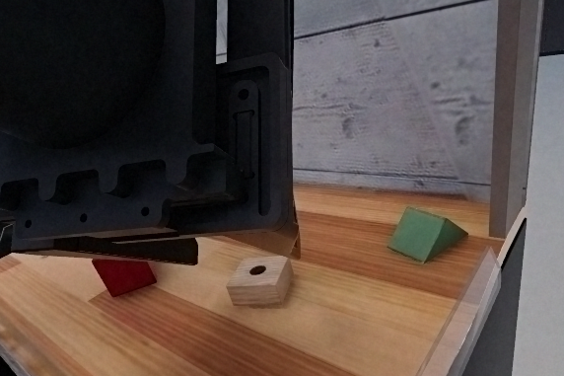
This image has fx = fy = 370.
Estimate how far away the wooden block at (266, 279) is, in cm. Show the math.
Real span ≈ 3.5 cm
Endpoints: (228, 281), (290, 279)
Span in the image = √((290 − 228)² + (281 − 279)²) = 62 px
Depth = focal length × real span ÷ span in the image = 370 × 3.5 ÷ 62 = 20.9 cm
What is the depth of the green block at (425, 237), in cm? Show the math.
Real span ≈ 3.2 cm
Endpoints: (398, 223), (447, 248)
Span in the image = √((447 − 398)² + (248 − 223)²) = 55 px
Depth = focal length × real span ÷ span in the image = 370 × 3.2 ÷ 55 = 21.5 cm
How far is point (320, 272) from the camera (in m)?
0.222
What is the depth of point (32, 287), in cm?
28.0
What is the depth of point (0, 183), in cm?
10.4
